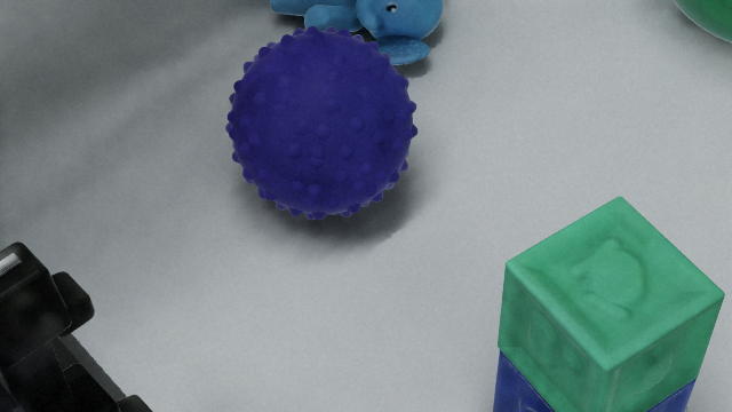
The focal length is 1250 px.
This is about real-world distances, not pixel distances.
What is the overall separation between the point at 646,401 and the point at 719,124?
0.701ft

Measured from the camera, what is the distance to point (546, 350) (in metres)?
0.44

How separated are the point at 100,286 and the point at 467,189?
0.18 meters

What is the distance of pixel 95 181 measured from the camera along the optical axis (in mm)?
605

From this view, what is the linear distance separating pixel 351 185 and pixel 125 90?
0.16 meters

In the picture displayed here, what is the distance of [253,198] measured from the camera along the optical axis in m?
0.60

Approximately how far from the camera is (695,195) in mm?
591

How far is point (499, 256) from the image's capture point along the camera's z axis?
0.57m

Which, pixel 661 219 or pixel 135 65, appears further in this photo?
pixel 135 65

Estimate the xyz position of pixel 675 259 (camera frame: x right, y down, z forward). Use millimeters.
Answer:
(107, 18, 435)

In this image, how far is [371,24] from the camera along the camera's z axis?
0.64 metres

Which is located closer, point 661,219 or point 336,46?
point 336,46

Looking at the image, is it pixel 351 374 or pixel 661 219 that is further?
pixel 661 219

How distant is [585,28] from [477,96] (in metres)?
0.08

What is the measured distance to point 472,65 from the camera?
649 millimetres

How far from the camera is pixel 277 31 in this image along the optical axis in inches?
26.35

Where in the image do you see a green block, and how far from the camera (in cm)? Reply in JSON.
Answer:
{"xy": [650, 330], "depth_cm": 41.6}

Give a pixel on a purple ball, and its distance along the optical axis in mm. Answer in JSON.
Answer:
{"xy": [343, 111], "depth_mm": 527}

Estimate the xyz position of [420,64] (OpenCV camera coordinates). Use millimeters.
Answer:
(28, -73, 651)
